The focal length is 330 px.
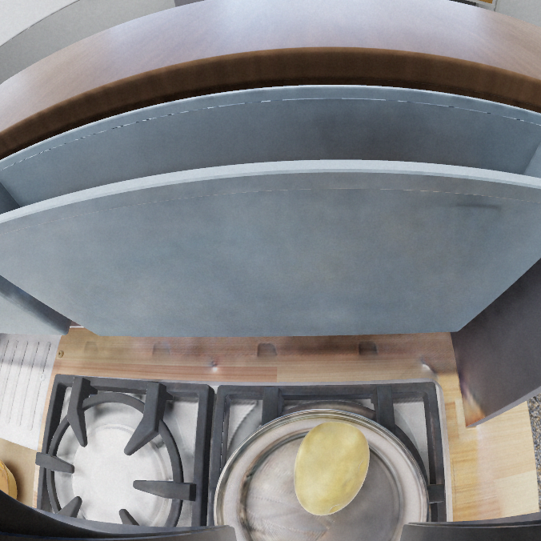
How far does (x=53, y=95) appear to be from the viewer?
24.2 cm

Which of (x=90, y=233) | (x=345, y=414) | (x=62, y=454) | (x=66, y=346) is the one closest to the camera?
(x=90, y=233)

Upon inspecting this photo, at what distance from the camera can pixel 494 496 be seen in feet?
0.455

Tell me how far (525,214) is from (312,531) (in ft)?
0.554

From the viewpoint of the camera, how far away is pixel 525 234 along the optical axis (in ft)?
0.281

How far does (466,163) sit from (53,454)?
0.293m

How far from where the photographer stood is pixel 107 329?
0.183 metres

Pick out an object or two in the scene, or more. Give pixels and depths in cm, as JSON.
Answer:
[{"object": "yellow potato", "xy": [332, 450], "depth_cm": 12.1}]

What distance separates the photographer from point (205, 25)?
0.946ft

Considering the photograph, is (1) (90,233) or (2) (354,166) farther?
(1) (90,233)

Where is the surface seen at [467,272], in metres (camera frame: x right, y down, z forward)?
(0.075, -0.001, 0.109)

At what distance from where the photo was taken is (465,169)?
7.0cm

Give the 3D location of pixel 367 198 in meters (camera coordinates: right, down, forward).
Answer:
(0.025, -0.019, 0.083)

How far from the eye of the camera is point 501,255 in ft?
0.320

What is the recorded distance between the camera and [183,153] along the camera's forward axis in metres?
0.116

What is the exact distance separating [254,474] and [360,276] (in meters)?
0.118

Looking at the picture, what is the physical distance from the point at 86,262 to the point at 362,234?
0.334 ft

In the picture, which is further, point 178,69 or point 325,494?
point 178,69
